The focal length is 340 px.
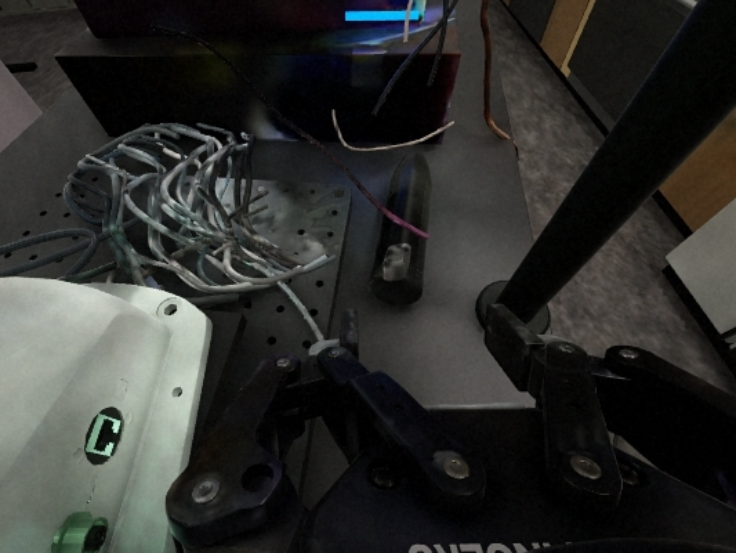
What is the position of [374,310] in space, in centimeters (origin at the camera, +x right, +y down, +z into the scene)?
(0.4, 2.7, 27.0)

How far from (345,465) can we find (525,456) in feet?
0.52

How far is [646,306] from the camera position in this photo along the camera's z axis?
126.6 cm

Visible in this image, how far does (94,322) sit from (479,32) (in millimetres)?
626

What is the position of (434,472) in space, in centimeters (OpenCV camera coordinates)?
(1.2, 3.8, 6.7)

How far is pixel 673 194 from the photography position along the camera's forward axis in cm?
138.5

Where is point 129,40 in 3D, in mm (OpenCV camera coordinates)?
(-248, -244, 336)

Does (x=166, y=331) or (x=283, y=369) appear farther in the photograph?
(x=166, y=331)

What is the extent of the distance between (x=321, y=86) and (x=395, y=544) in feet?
1.20

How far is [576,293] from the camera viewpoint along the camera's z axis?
1294 mm

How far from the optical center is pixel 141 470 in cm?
16.0

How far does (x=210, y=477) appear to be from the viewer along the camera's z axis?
0.07m

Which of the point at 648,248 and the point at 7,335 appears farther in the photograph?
the point at 648,248

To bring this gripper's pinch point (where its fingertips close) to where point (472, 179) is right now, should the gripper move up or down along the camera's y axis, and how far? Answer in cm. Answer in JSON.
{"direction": "up", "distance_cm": 12.0}

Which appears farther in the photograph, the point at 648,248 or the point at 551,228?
the point at 648,248

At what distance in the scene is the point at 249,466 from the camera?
0.236 ft

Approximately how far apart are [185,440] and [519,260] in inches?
10.74

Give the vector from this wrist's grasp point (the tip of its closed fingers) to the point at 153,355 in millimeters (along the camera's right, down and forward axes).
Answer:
(-144, 22, 11)

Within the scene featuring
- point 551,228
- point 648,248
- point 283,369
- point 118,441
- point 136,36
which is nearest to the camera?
point 283,369

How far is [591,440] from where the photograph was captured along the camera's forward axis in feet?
0.25

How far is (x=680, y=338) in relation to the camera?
1.20 m

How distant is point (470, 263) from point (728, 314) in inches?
48.61

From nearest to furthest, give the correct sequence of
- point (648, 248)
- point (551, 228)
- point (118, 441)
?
point (118, 441) → point (551, 228) → point (648, 248)

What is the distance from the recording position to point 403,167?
30.8 centimetres

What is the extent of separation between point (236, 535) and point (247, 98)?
38.3cm

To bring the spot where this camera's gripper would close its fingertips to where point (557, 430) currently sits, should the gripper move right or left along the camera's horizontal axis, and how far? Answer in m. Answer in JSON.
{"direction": "right", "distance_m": 0.017}

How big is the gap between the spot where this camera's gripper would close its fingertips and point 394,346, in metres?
0.09
